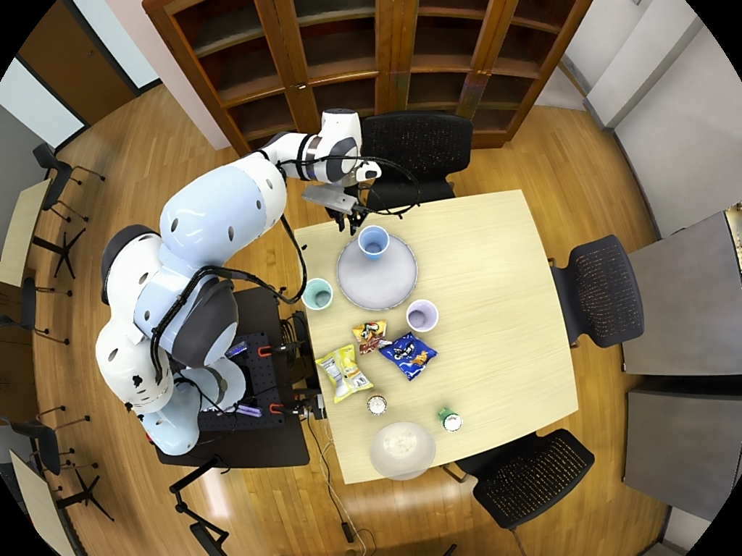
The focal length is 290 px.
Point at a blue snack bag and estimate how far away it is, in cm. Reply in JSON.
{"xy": [406, 360], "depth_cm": 85.2}
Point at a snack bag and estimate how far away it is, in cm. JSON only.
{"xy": [363, 333], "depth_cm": 88.7}
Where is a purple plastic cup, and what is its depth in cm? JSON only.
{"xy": [425, 321], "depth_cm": 90.7}
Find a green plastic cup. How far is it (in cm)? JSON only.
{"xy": [317, 294], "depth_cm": 93.8}
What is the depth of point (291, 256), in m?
1.711
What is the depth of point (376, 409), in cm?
76.4
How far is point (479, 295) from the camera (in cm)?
93.5
